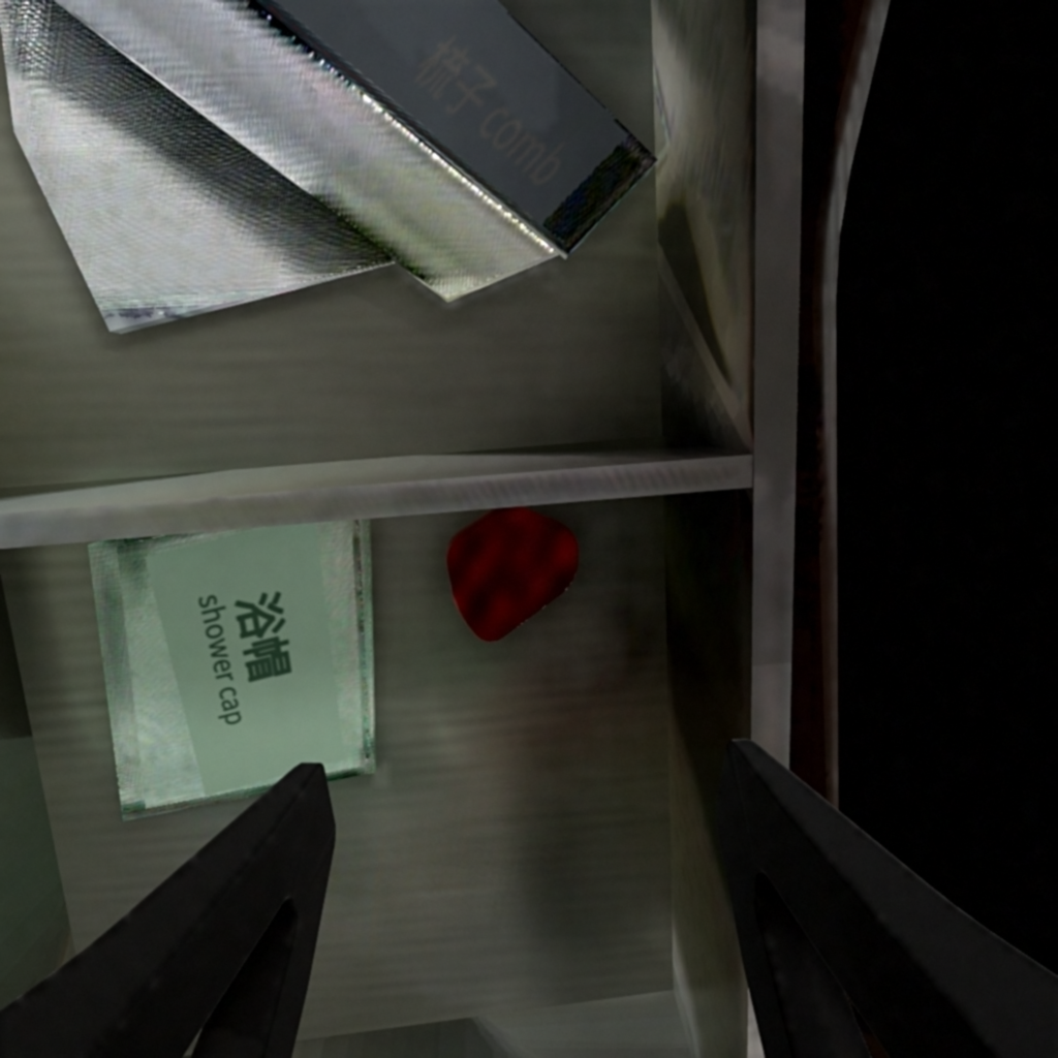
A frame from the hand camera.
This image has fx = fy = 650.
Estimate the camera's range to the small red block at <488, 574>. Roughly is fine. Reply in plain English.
Somewhere near 0.20 metres.
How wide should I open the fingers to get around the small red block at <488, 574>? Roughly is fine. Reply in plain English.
0.04 metres or so.
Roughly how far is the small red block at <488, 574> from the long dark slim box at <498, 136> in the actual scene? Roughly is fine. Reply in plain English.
Estimated: 0.12 metres.
